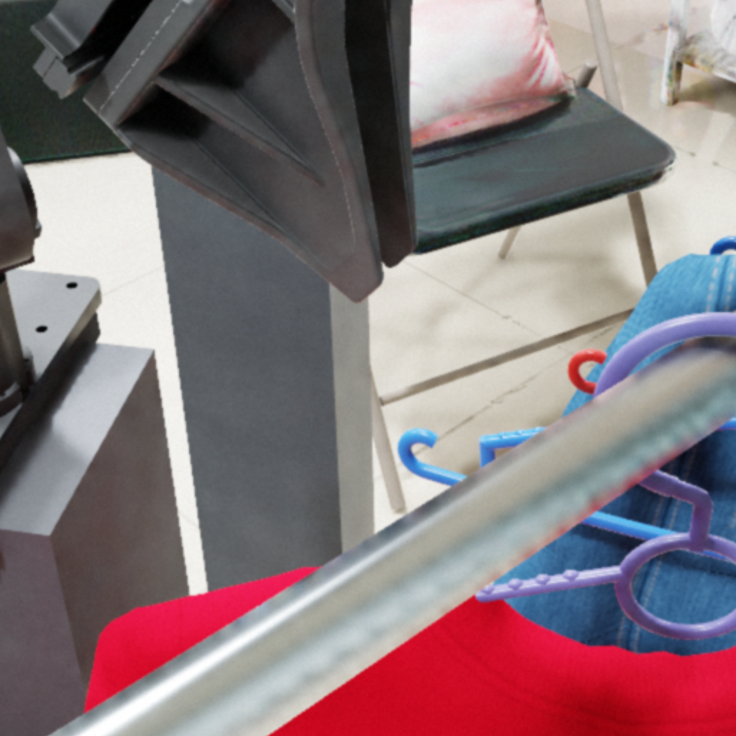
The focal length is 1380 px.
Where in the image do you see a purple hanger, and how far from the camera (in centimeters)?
(725, 546), 39.8 centimeters

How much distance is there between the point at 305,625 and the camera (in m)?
0.282

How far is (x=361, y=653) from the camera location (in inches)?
11.36

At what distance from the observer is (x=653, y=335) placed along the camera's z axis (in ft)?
1.171

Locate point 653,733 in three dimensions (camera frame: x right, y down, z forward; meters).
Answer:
(0.090, 0.116, 0.436)

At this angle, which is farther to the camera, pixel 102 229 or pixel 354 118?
pixel 102 229

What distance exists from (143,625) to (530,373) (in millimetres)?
1490

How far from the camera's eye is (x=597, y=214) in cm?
224.7

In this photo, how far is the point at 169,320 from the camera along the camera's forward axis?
80.12 inches

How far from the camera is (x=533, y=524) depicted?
314mm

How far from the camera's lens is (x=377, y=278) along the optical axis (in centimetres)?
35.6

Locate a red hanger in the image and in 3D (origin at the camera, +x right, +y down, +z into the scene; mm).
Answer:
(584,385), at (96, 8, 608)

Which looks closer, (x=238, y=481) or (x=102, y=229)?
(x=238, y=481)

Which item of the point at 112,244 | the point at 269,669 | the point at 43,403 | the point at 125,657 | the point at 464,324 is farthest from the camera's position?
the point at 112,244

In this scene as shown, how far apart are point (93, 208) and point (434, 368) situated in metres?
0.715

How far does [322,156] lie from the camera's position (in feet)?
1.112

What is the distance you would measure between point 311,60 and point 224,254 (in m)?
0.812

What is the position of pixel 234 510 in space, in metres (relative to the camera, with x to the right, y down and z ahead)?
(-0.126, 0.134, 1.293)

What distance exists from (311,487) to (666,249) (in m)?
1.082
